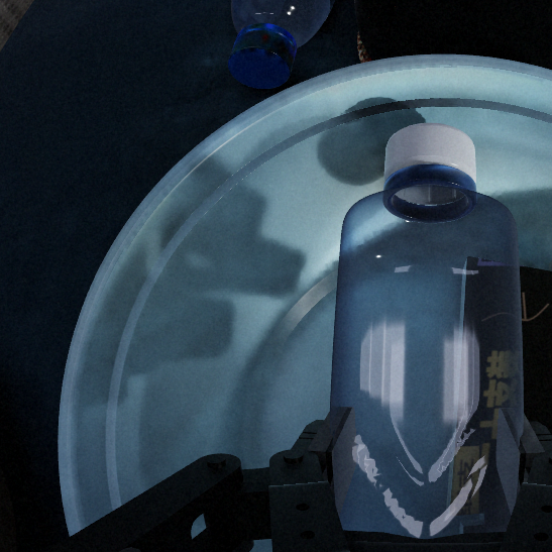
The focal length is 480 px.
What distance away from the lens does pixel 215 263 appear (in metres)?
0.185

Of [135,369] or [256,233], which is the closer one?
[135,369]

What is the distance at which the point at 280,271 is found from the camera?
8.20 inches

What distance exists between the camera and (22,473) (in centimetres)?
24.6

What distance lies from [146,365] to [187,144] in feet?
0.532

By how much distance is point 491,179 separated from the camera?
17.9 centimetres

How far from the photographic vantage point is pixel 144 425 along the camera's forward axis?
0.540 ft

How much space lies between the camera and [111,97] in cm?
32.5

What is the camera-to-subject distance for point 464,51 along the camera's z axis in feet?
0.608

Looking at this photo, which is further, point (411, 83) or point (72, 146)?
point (72, 146)

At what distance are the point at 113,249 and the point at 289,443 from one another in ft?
0.379

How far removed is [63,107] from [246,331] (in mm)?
256

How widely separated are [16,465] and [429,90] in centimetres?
29.6

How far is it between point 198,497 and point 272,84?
0.237 metres

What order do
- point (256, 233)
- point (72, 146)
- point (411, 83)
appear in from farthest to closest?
point (72, 146) → point (256, 233) → point (411, 83)

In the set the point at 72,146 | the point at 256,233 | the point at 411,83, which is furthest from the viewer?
the point at 72,146

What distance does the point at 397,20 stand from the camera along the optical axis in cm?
20.3

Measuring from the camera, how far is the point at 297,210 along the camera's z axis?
193 mm

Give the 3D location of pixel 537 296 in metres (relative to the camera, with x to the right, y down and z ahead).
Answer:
(0.111, 0.008, 0.181)

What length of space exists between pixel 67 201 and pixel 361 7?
217 millimetres

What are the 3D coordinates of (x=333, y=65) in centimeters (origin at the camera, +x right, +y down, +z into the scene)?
(3.0, -13.4, 28.2)

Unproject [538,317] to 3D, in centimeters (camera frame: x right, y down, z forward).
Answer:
(11.0, 1.7, 17.7)
